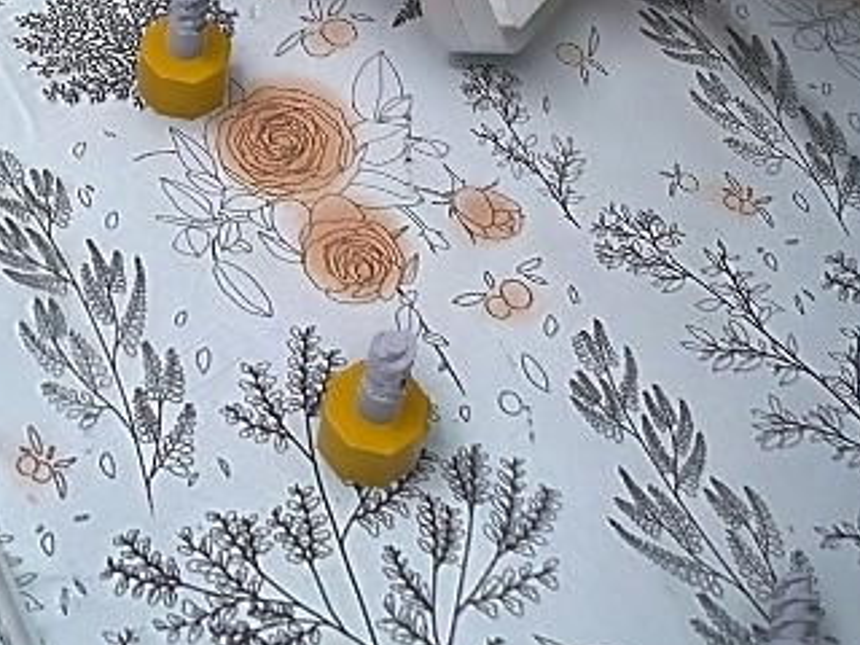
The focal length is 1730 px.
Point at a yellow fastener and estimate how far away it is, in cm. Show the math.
Location: (194, 44)
Endpoints: (142, 35), (230, 48)
Size in pixels = √((230 - 142)² + (48 - 35)²) = 89 px
Physical size ≈ 2.4 cm
Distance = focal length · physical size / size in pixels = 1730 · 2.4 / 89 = 46.7 cm
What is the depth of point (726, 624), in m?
0.390
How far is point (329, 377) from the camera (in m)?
0.425
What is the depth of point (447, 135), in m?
0.478
